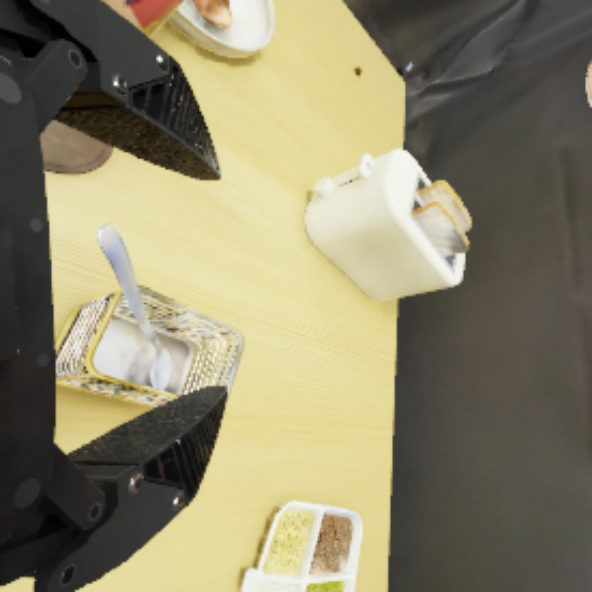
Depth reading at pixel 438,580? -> Approximately 24.6 inches
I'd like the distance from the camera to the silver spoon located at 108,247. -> Approximately 11.6 inches
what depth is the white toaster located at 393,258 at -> Approximately 22.5 inches
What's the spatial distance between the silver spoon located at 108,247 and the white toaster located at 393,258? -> Approximately 15.4 inches
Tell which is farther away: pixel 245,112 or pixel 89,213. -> Pixel 245,112
